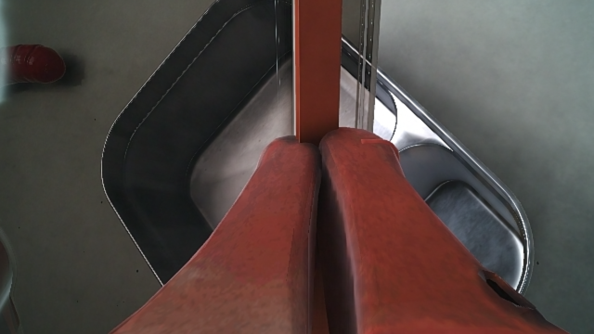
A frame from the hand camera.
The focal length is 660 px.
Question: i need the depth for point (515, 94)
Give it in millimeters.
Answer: 334 mm

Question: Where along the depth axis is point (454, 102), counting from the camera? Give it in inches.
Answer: 14 in

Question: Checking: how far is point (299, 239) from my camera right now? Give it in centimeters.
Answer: 7 cm

